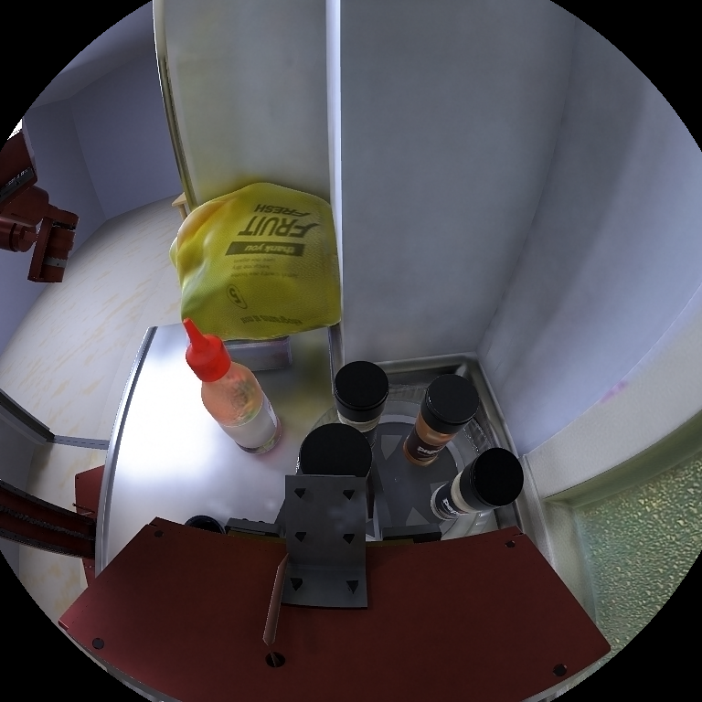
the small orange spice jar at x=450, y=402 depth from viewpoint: 184 mm.
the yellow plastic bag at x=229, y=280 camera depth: 221 mm.
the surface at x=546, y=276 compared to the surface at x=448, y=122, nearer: The surface at x=448, y=122.
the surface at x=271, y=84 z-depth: 181 mm.
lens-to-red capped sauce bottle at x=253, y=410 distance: 228 mm.
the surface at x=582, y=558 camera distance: 144 mm.
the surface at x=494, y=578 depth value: 63 mm.
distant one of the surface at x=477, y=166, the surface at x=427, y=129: The surface at x=477, y=166.
